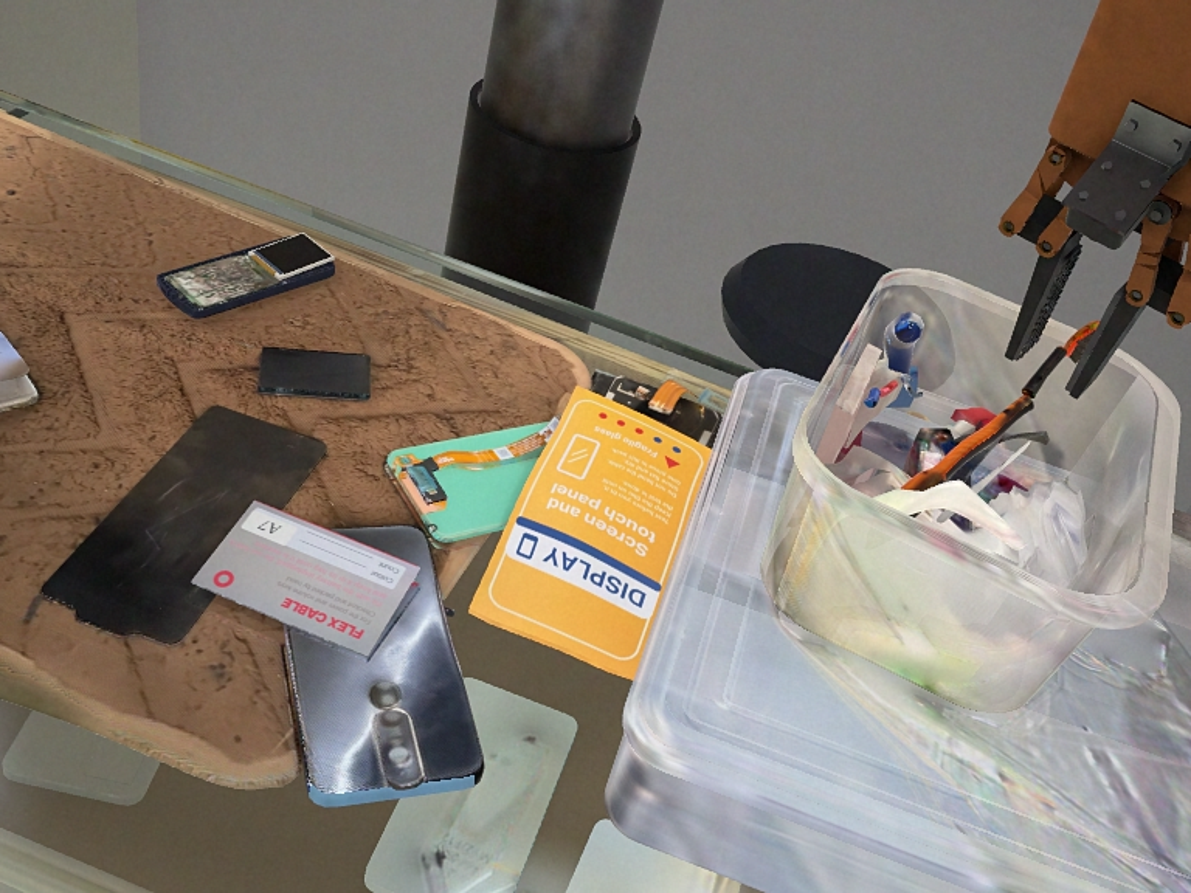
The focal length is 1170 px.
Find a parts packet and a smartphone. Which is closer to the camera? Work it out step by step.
Parts packet: pixel (284, 569), depth ≈ 58.2 cm
Smartphone: pixel (400, 748), depth ≈ 52.5 cm
Compare the depths: 52.5 < 58.2
Closer to the camera: smartphone
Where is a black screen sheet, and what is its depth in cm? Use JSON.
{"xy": [165, 509], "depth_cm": 61.1}
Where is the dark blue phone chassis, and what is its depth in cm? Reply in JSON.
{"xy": [315, 273], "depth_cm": 78.7}
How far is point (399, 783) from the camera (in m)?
0.511
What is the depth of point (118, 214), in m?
0.803
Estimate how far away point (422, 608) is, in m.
0.590
